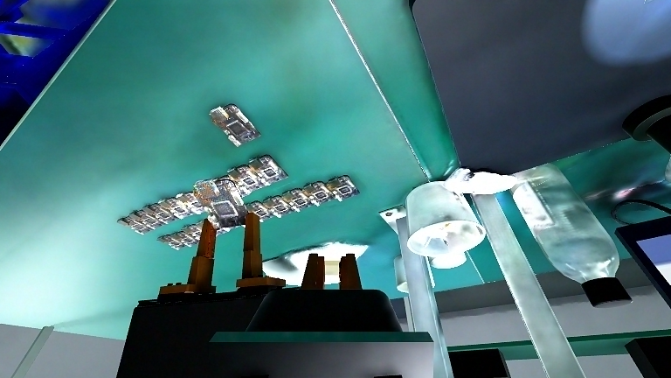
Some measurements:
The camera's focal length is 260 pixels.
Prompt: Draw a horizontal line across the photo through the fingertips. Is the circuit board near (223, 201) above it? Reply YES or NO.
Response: YES

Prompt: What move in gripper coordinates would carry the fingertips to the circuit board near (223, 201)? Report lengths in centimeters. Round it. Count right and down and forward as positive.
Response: -10, 3, 11

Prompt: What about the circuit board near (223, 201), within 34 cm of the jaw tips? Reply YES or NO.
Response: YES

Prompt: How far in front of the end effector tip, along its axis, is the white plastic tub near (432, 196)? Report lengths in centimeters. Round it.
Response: 23

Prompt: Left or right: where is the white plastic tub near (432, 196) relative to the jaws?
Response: right

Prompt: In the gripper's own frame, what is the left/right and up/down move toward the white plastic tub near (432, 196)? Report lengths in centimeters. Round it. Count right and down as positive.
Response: 14, 9

